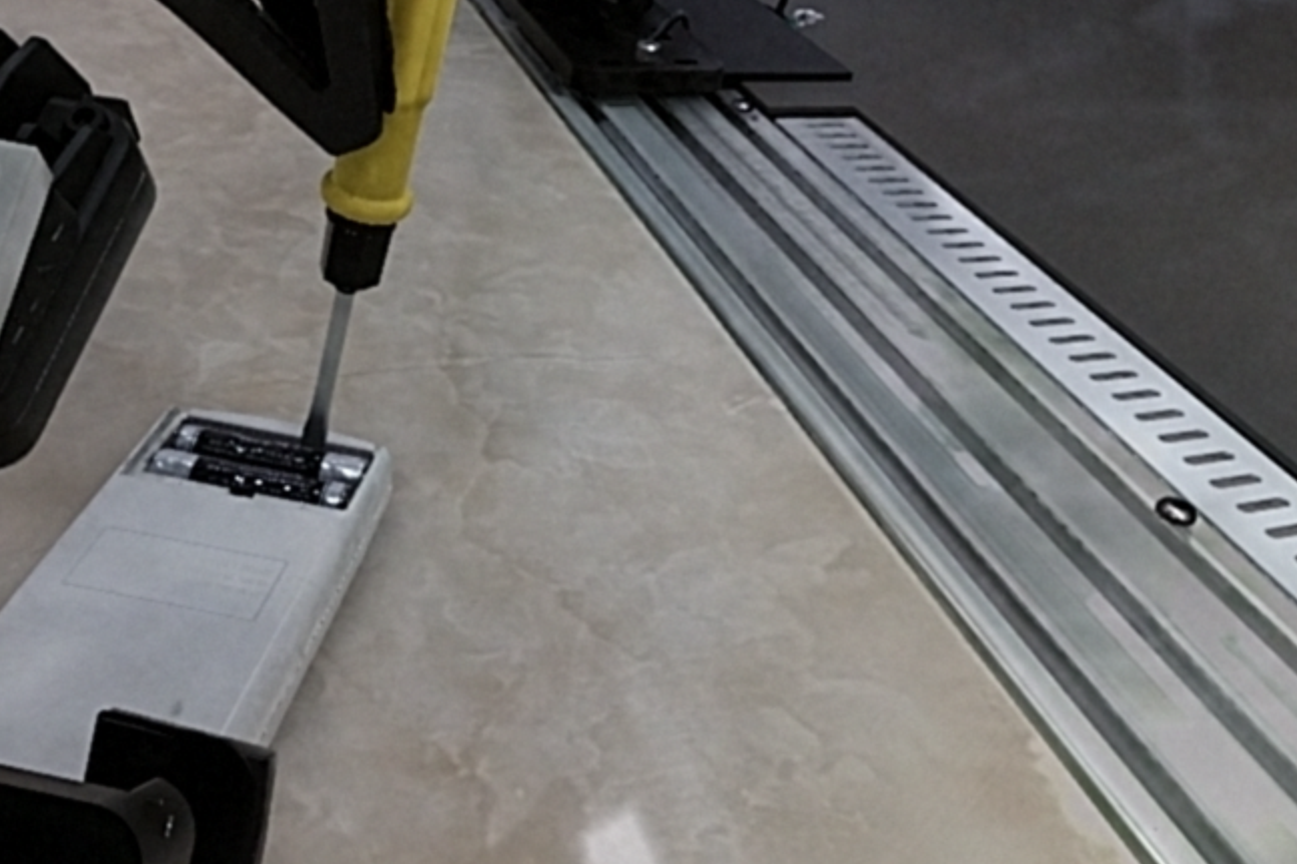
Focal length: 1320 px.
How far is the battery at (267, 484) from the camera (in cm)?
28.7
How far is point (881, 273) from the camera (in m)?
0.453
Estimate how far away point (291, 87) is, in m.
0.245
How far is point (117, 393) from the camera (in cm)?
33.3
